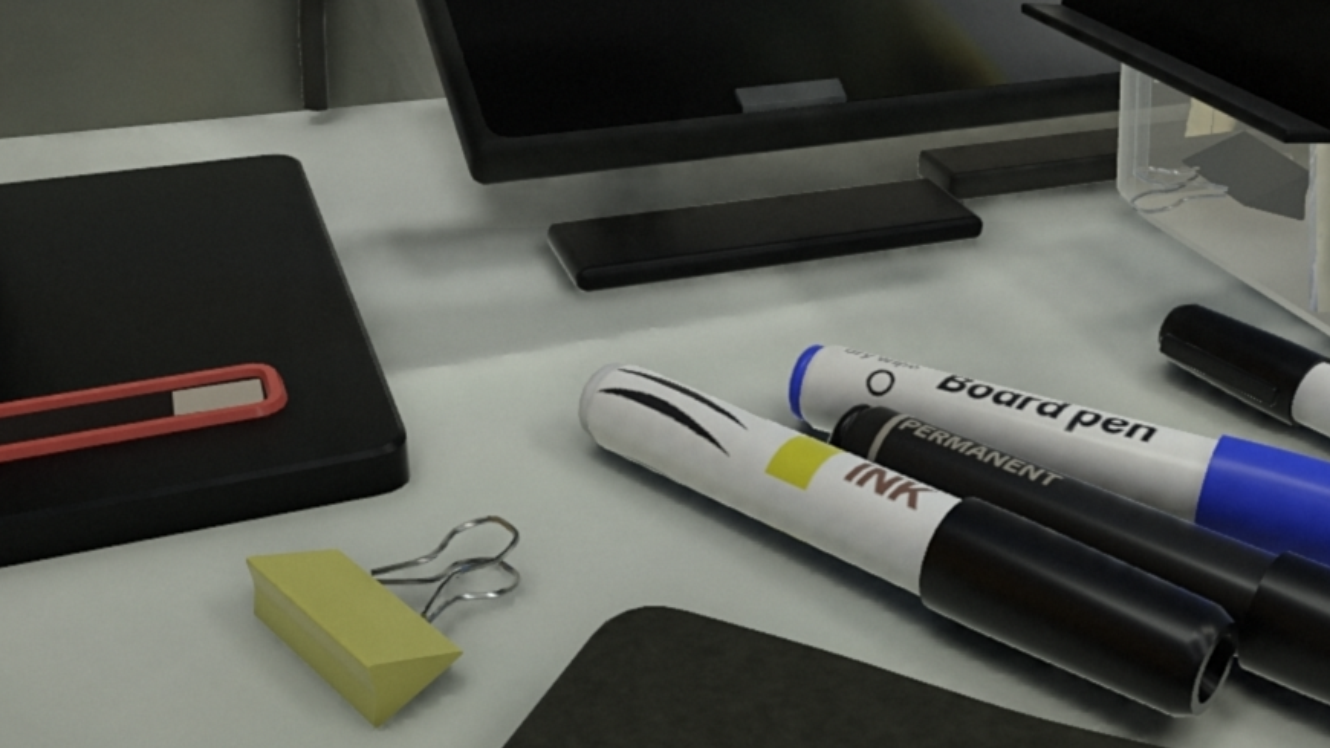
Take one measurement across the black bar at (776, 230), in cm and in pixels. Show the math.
Physical size ~ 11.3 cm
Edges: (559, 258), (967, 207)
Size in pixels = sqrt((967 - 559)**2 + (258 - 207)**2) = 411 px
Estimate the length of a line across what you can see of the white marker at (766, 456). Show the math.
Physical size ~ 1.8 cm
Edges: (741, 512), (780, 425)
Size in pixels = sqrt((780 - 741)**2 + (512 - 425)**2) = 95 px
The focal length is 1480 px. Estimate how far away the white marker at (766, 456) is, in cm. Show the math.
Depth = focal length * physical size / size in pixels = 1480 * 1.8 / 95 = 28.0 cm
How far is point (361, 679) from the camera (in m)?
0.23
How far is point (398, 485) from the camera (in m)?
0.29
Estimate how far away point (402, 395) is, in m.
0.32
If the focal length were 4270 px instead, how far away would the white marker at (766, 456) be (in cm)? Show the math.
Depth = focal length * physical size / size in pixels = 4270 * 1.8 / 95 = 80.9 cm
